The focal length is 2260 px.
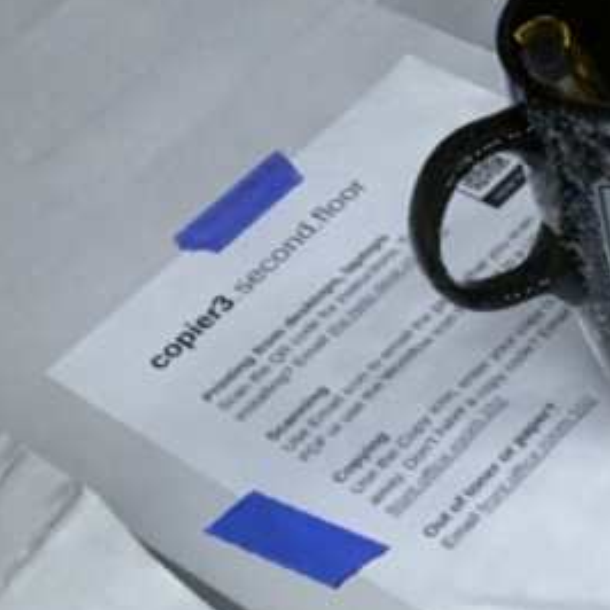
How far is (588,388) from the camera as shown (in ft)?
2.703

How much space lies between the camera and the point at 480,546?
0.785 m

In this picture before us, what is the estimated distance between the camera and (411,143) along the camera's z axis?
0.938m

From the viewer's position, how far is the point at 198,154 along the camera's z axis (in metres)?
0.963

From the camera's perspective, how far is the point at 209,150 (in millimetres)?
964

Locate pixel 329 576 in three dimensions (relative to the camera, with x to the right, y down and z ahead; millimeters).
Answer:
(8, 95, 791)

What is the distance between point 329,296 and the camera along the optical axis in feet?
2.908

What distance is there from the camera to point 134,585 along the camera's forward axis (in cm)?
74.7

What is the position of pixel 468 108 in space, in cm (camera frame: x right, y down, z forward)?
(6.9, -8.2, 94.3)

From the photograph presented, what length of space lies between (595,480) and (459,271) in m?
0.121

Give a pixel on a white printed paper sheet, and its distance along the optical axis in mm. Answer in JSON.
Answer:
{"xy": [443, 409], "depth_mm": 829}

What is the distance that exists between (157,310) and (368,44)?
0.169 m

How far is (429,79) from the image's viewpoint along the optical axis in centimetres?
96.1
